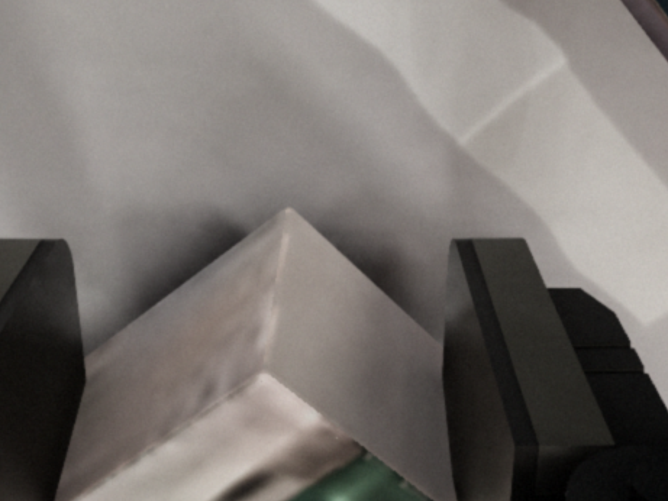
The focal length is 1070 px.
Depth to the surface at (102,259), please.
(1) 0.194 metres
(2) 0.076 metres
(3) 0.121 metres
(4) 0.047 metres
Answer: 3
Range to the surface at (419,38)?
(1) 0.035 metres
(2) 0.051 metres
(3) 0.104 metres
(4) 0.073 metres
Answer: 3
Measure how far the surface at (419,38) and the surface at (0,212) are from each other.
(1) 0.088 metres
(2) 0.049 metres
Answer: 2
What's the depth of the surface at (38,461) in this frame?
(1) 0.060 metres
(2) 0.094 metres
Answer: 2
